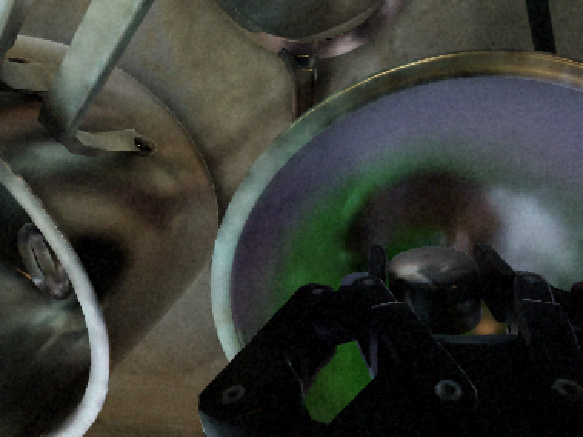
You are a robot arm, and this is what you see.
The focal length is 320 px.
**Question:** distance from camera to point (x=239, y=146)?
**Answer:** 19.5 cm

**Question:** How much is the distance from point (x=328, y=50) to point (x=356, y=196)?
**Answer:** 7.5 cm

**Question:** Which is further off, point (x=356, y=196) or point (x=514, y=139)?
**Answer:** Point (x=356, y=196)

